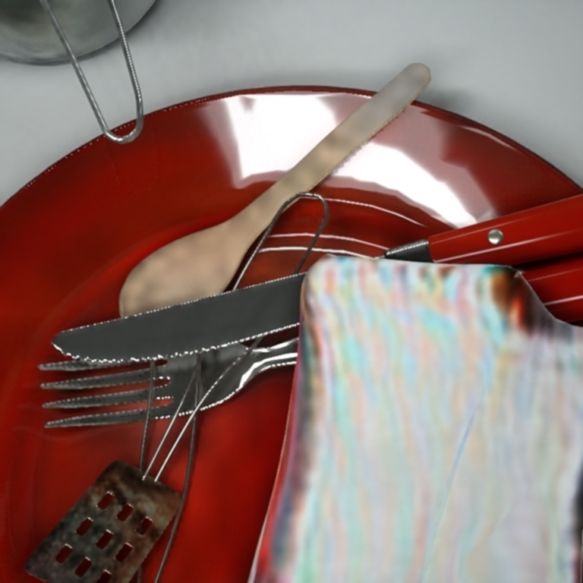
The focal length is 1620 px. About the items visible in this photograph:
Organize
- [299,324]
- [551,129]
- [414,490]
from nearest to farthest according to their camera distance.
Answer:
[414,490]
[299,324]
[551,129]

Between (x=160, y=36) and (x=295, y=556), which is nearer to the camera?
(x=295, y=556)

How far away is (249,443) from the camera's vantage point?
507 millimetres

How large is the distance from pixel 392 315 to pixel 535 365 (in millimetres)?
44

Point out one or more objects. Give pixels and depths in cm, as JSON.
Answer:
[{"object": "metal utensil", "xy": [193, 434], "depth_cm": 50.6}, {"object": "saucepan", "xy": [57, 24], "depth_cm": 48.2}, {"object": "wooden spoon", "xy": [181, 262], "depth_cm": 52.4}, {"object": "metal utensils", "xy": [140, 496], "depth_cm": 50.0}, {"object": "grey utensil", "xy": [210, 326], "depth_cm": 50.9}]

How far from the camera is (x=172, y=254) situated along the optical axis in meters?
0.52

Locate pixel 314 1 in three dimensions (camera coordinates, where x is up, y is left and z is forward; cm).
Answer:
(10.1, -0.8, 56.5)

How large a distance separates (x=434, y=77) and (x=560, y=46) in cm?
4.4

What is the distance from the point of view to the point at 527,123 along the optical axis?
542 mm

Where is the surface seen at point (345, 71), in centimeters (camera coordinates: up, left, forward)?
(7.5, -1.9, 55.4)

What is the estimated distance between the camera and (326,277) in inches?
18.91

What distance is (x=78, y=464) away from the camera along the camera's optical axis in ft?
1.68

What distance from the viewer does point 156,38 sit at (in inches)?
22.27

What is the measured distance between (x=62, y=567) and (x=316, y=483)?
8.3 centimetres

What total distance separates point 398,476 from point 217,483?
0.07 m

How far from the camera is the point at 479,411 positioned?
464 millimetres

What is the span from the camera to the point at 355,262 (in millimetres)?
480

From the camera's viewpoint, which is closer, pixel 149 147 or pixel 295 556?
pixel 295 556
